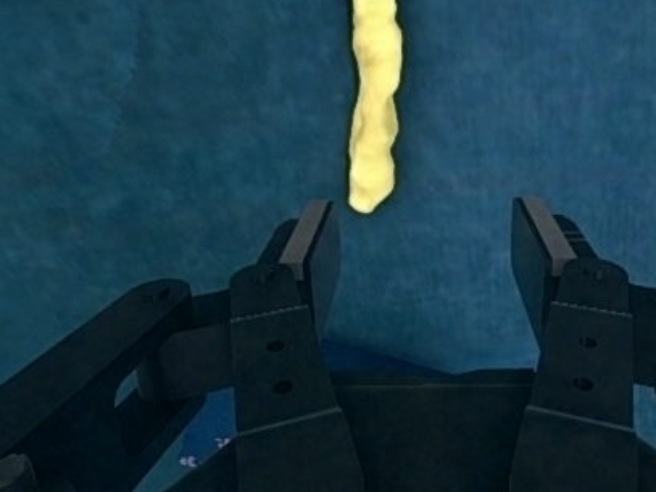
nearer the camera? point (149, 266) or point (261, 73) -> Point (261, 73)
Judging from the image, how far is point (261, 73) from the lumpy yellow stick @ (369, 184)? -> 6.7cm
Estimate depth: the lumpy yellow stick @ (369, 184). -> 25.0cm
depth of point (234, 121) -> 25.5cm
Work out which of point (331, 86) and point (614, 325) is closer to the camera. -> Point (614, 325)
